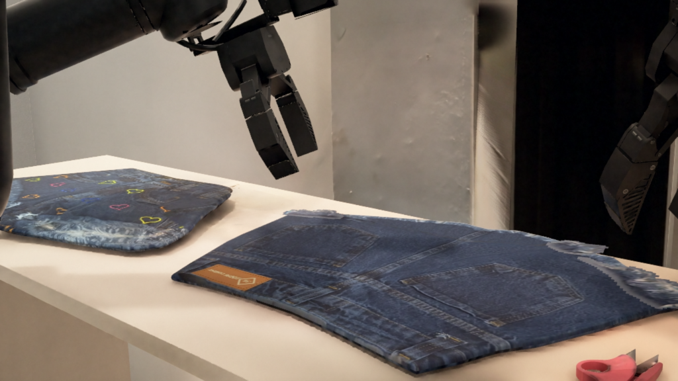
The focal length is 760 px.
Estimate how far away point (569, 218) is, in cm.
104.1
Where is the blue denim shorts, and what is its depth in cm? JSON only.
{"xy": [326, 272], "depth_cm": 71.5}
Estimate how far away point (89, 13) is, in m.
0.723
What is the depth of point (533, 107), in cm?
104.8
